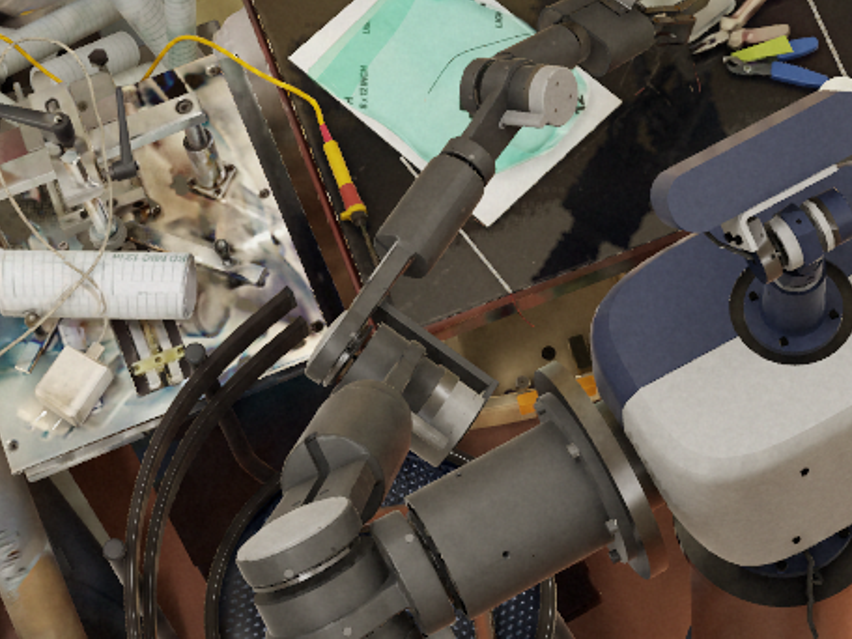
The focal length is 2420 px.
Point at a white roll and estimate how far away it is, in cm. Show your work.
Location: (114, 275)
Edge pixels: (123, 252), (123, 319)
Size in pixels = 319 - 252 = 67 px
Real size ~ 6.9 cm
Distance from the camera = focal length * real size / size in pixels = 2420 * 6.9 / 67 = 249.2 cm
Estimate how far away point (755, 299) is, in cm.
174.1
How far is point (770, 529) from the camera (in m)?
1.813
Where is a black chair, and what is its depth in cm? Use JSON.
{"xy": [232, 593], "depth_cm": 253.6}
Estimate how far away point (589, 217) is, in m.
2.524
